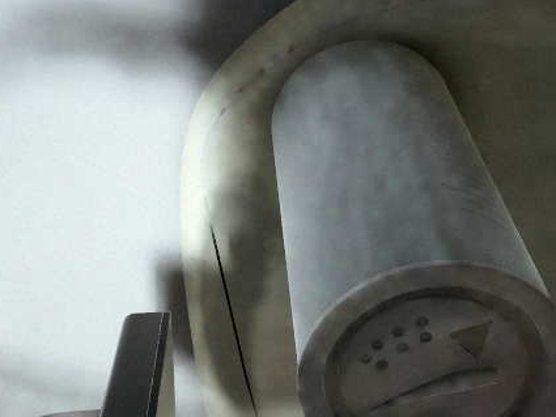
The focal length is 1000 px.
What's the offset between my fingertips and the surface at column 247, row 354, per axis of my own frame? left by 29 millimeters, then down by 45 millimeters, then forward by 80 millimeters
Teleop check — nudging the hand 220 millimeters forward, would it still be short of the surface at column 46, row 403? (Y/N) N
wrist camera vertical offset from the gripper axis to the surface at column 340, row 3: up by 48 millimeters
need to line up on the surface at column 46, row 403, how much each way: left by 84 millimeters, then down by 65 millimeters
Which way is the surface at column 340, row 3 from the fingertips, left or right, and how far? left by 9 millimeters
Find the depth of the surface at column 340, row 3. 218 millimeters
